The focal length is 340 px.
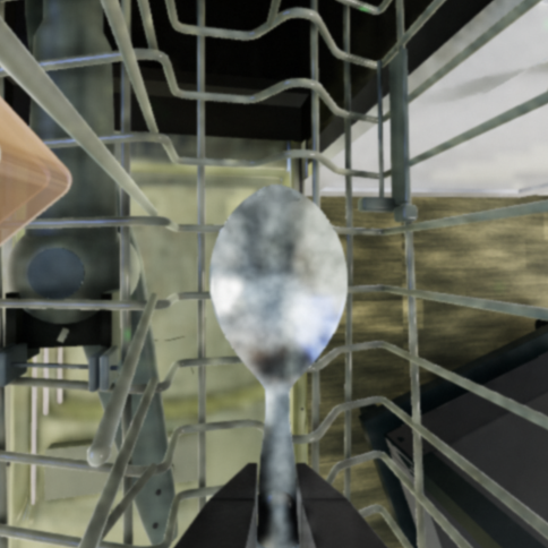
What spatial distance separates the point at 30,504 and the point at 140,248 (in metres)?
0.353

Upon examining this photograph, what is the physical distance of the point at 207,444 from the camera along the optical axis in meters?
0.504

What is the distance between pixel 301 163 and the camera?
19.66 inches

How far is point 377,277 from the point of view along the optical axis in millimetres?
850

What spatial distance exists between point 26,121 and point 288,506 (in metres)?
0.590

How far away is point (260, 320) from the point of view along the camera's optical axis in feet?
0.370

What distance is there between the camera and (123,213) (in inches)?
5.00

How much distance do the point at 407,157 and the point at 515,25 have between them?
11.6 centimetres

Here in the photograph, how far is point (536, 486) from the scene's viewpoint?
0.683 m

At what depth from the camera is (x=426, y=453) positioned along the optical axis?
0.637 m

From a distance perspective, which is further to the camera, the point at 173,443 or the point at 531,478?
the point at 531,478

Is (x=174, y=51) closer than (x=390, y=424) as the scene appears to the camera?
Yes

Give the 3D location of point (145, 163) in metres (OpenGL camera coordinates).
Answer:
(-0.176, 0.153, -0.456)

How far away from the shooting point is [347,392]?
0.630 ft

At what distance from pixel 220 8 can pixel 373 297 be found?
0.669 m

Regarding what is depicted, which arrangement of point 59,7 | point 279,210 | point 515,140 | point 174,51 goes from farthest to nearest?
1. point 174,51
2. point 515,140
3. point 59,7
4. point 279,210

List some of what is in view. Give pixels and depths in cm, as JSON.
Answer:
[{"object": "spoon", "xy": [296, 266], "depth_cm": 11.0}]

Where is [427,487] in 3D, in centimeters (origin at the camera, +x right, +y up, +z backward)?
(25.6, -35.3, -60.7)
